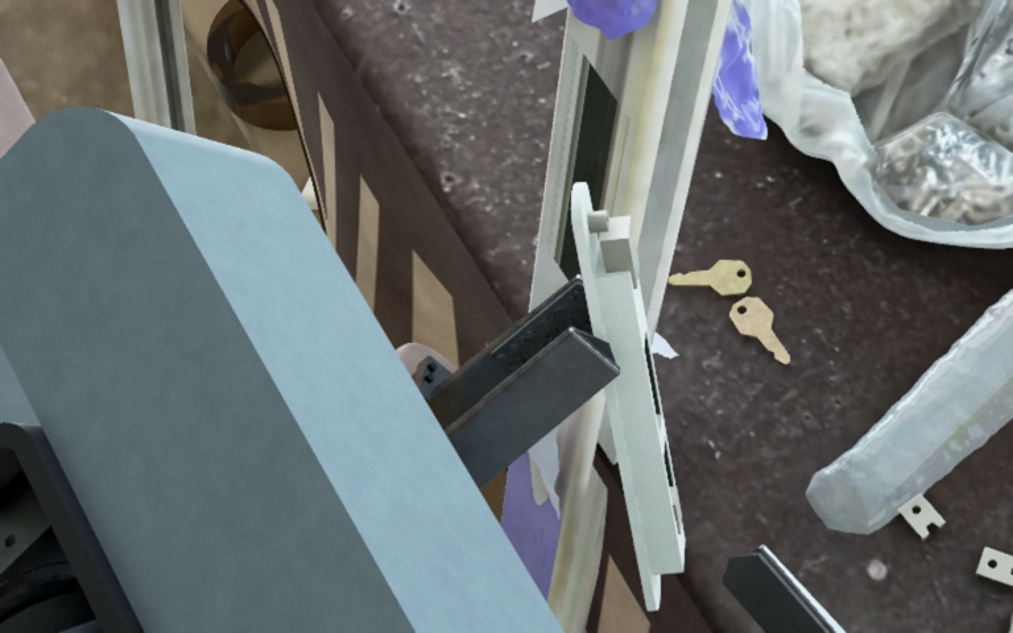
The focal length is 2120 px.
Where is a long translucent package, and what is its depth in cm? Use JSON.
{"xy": [879, 492], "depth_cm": 104.0}
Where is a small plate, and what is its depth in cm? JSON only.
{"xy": [999, 574], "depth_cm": 103.0}
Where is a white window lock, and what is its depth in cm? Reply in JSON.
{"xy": [623, 303], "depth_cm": 78.0}
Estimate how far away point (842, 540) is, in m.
1.05
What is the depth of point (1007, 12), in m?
1.14
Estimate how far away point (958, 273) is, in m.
1.11
